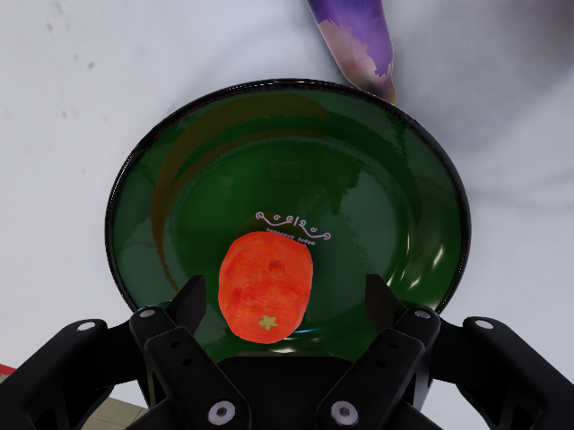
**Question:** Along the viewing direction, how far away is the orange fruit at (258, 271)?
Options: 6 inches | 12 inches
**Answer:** 6 inches

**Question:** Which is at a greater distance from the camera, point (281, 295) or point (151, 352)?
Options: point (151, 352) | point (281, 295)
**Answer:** point (281, 295)

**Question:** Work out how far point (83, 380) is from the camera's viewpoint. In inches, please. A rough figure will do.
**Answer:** 4 inches.

